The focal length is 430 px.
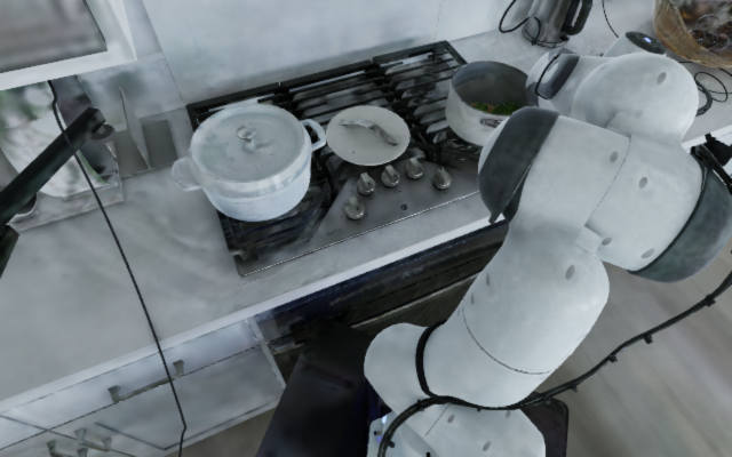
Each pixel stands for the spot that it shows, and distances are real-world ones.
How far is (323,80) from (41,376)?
906 millimetres

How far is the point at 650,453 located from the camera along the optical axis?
1.565 meters

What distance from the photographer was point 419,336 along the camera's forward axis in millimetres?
539

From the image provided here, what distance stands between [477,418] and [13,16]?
0.617 metres

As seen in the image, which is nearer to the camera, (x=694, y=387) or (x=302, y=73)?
(x=302, y=73)

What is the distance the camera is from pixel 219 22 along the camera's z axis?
1.023 meters

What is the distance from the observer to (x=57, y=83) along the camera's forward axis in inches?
38.03

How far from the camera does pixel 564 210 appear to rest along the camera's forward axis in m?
0.371

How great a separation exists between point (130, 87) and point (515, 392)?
108.5cm

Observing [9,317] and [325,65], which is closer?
[9,317]

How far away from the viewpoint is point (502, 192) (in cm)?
39.0

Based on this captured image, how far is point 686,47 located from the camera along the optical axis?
1283mm

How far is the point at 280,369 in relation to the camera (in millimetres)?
1204

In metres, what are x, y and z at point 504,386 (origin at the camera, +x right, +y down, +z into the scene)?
(0.134, 0.152, 0.415)

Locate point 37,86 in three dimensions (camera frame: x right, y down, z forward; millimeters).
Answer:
(-582, -252, 765)

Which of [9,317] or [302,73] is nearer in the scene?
[9,317]

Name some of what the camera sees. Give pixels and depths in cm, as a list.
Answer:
- steel electric kettle (554, 23): 129.4 cm
- white lid (353, 130): 103.8 cm
- hob grate (427, 150): 103.5 cm
- dutch oven lid (261, 149): 85.1 cm
- light blue pot (268, 203): 83.4 cm

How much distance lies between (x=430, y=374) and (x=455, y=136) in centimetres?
70.1
